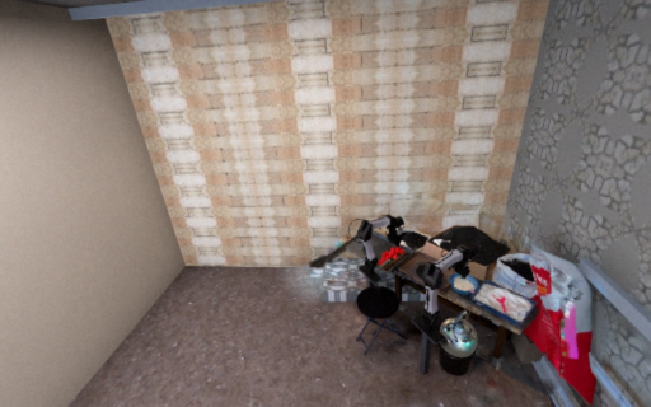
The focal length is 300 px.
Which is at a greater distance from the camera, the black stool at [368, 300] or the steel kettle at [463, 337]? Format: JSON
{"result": "black stool"}
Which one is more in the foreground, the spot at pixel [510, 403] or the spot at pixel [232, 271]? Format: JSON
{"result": "spot at pixel [510, 403]"}
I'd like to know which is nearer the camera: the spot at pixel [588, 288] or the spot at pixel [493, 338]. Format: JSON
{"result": "spot at pixel [588, 288]"}
